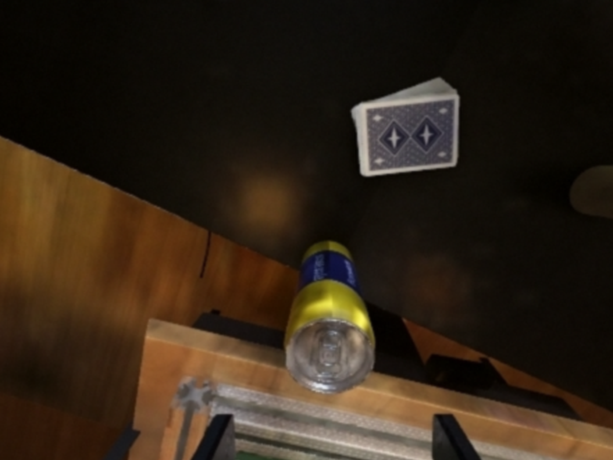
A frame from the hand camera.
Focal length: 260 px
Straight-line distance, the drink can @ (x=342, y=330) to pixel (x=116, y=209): forty-eight inches.
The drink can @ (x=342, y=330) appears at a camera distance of six inches.
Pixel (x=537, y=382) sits forty-six inches from the camera.
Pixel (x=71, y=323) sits forty-nine inches from the camera.
